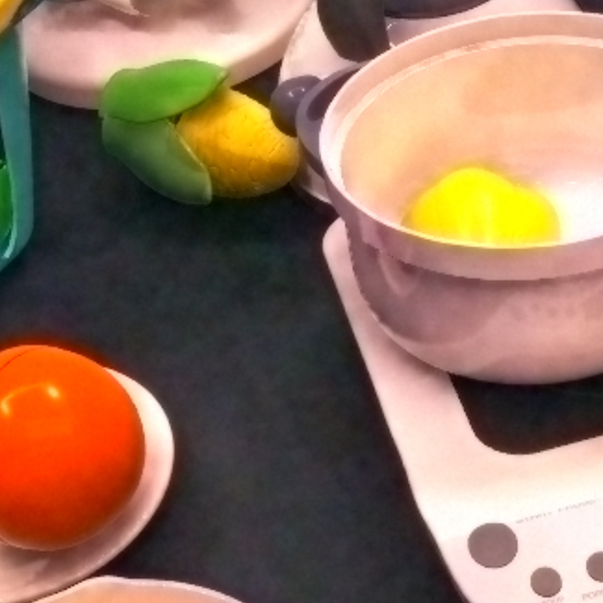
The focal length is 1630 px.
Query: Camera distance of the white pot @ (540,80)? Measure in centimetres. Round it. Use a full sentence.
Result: Relative to the camera, the white pot @ (540,80) sits at a depth of 50 centimetres.
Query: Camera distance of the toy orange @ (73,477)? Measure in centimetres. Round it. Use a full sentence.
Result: Relative to the camera, the toy orange @ (73,477) sits at a depth of 44 centimetres.
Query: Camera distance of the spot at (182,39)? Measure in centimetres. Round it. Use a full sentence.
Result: Relative to the camera, the spot at (182,39) sits at a depth of 67 centimetres.
